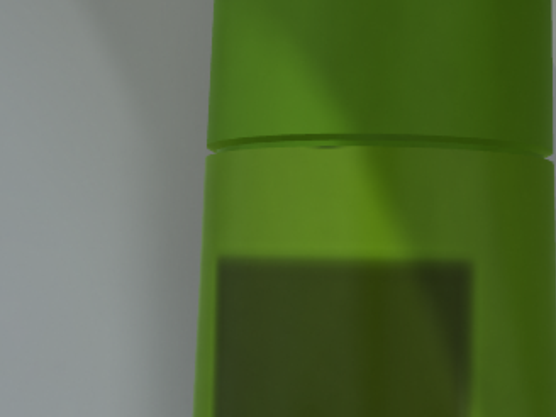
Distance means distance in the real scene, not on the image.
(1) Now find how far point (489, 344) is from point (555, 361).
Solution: Around 0.4 inches.
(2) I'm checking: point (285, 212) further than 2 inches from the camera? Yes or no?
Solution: Yes.
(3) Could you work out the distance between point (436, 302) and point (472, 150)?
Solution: Around 0.5 inches.
